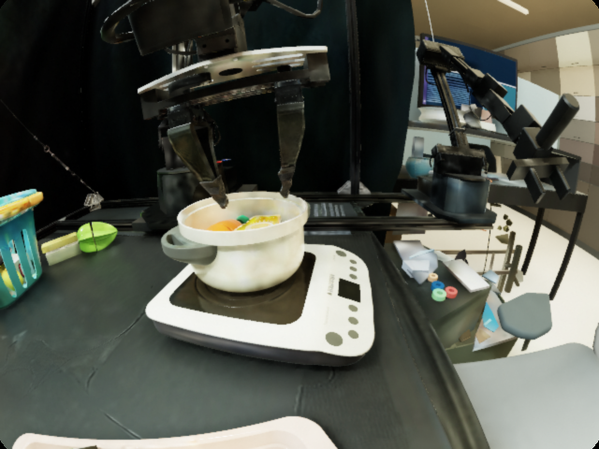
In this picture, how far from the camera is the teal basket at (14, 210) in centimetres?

Estimated at 16.9 cm.

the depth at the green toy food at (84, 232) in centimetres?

It's roughly 32.3 cm from the lens.

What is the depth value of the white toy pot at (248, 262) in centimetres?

Roughly 18.1 cm.

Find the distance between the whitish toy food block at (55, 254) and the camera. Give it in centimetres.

Close to 28.8 cm.

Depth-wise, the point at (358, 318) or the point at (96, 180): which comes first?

The point at (358, 318) sits closer.

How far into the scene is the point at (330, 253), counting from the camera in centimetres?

26.4 cm or so.

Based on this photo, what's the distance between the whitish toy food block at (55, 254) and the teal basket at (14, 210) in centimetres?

My estimate is 15.1 cm.

